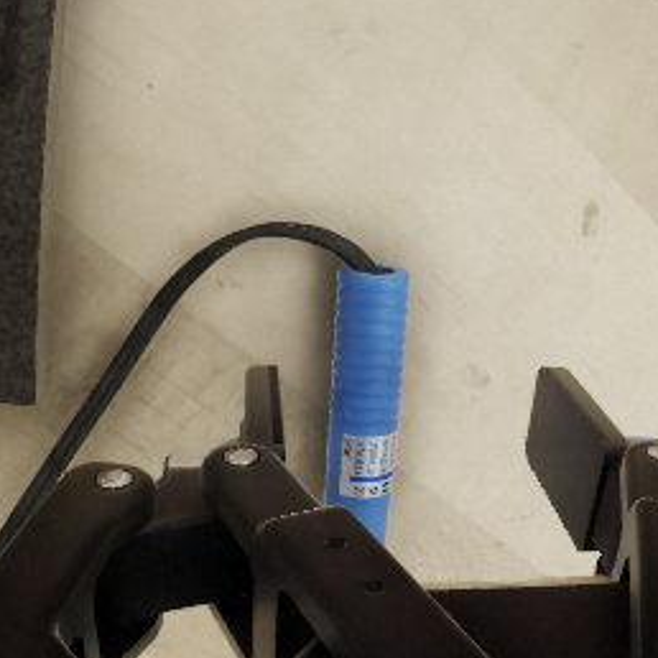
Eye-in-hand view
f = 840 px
The depth of the surface at (225, 192) is 0.187 m.
The distance separating the surface at (225, 192) and the blue soldering iron located at (355, 485) is roughly 0.075 m.
The camera sees the surface at (439, 251) at a depth of 0.199 m.
Relative to the camera, the blue soldering iron located at (355, 485) sits at a depth of 0.195 m.
Comparing the surface at (26, 539) with the surface at (309, 345), the nearer to the camera is the surface at (26, 539).
